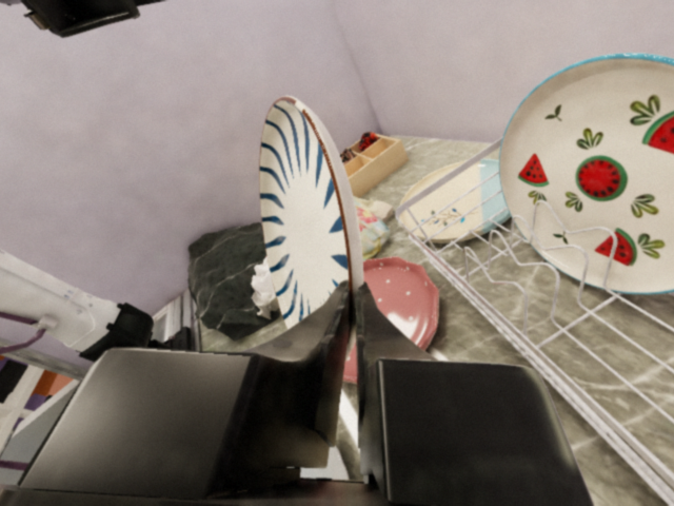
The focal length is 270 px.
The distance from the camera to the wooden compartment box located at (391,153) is 24.4 in.
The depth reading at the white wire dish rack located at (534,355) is 7.5 in.
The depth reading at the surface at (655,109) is 6.6 in.
